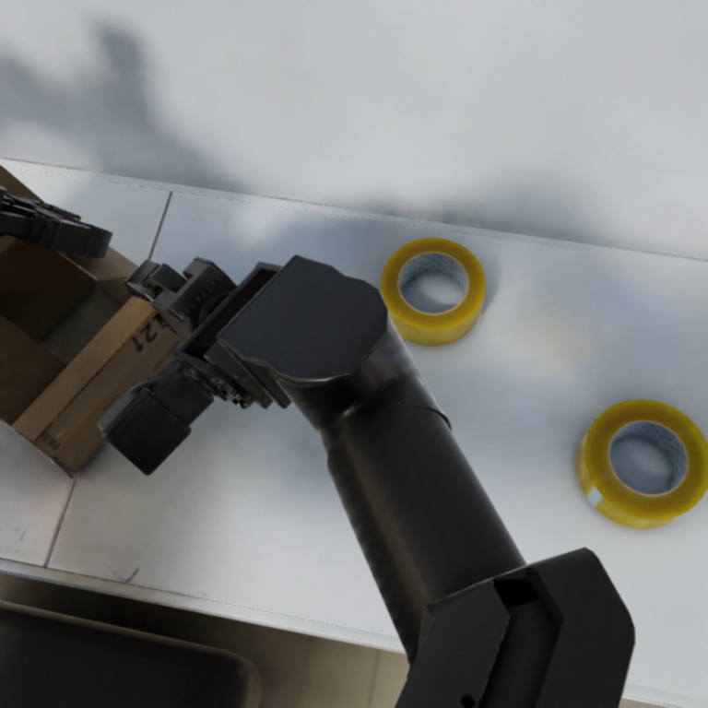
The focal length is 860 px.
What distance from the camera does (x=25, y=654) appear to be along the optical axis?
1142mm

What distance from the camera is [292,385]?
476 mm

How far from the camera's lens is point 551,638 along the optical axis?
1.137 feet

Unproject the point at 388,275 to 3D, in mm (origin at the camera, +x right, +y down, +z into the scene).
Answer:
(39, -90, 976)

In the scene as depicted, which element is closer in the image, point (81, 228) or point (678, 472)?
point (81, 228)

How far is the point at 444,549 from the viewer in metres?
0.411

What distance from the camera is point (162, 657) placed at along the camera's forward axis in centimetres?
113.7

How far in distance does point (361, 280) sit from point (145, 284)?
0.292 m

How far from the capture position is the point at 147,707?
1.110 meters

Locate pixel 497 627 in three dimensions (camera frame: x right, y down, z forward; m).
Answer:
(0.057, 0.109, 0.341)

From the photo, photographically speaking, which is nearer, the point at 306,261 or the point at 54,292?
the point at 306,261

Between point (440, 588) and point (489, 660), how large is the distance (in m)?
0.072

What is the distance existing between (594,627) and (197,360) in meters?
0.341

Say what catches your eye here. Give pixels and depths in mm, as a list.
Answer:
- yellow tape roll [656, 418]: 895 mm

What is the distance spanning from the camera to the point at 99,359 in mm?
769

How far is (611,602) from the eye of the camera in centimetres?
35.2

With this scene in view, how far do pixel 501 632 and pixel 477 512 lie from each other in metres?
0.097

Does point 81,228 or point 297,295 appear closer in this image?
point 297,295
